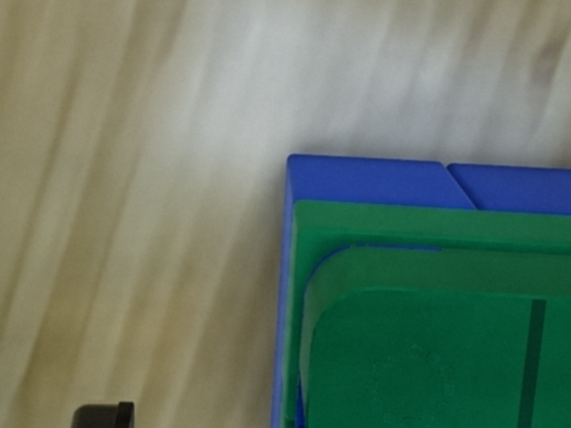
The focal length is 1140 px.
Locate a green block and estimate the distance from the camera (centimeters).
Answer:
[416, 360], 15.5 centimeters

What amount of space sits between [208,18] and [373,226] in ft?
0.21

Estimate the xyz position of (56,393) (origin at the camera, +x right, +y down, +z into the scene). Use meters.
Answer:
(-0.047, 0.037, 0.238)

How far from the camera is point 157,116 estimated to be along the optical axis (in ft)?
0.73

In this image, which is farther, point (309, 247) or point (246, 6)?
point (246, 6)

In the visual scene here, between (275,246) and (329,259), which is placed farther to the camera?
(275,246)

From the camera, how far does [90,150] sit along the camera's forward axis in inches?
8.87

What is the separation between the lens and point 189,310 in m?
0.23

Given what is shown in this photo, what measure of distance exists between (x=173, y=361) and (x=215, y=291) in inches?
0.69

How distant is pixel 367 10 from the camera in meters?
0.22

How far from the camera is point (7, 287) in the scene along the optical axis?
0.761ft

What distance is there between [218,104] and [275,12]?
21mm

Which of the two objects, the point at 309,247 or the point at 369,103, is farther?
the point at 369,103

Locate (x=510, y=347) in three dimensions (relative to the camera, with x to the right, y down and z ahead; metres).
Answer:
(0.030, 0.018, 0.155)

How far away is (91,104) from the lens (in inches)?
8.78

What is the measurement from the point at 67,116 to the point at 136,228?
2.6cm

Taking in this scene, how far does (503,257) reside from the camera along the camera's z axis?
6.69 inches

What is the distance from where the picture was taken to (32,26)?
21.9cm
